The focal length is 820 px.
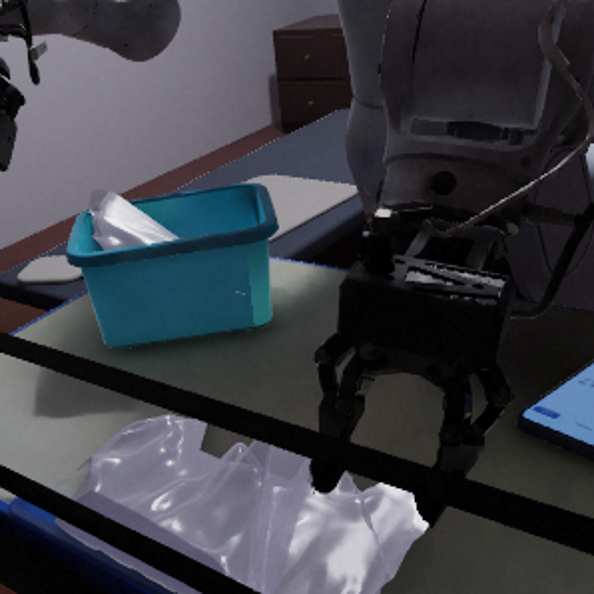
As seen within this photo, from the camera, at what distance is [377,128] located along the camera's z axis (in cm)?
91.8

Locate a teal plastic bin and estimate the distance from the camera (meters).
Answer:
(144, 311), 0.740 meters

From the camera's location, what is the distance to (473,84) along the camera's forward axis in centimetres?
44.5

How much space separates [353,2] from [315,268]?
10.71 inches

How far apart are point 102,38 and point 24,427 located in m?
0.595

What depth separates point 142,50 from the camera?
1105mm

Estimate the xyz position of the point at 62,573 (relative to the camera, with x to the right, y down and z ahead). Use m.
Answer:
(-0.192, 0.227, 0.640)

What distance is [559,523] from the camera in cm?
26.2

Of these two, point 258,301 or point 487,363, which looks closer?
point 487,363

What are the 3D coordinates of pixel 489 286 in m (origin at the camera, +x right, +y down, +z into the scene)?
(0.077, -0.003, 0.346)

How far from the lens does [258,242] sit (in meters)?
0.727

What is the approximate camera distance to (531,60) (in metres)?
0.431

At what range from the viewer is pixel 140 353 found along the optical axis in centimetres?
74.7

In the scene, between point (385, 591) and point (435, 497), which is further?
point (385, 591)

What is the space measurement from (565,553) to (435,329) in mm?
215

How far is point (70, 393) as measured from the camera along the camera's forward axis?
2.270ft

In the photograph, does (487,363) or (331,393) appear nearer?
(487,363)

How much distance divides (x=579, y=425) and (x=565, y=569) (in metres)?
0.129
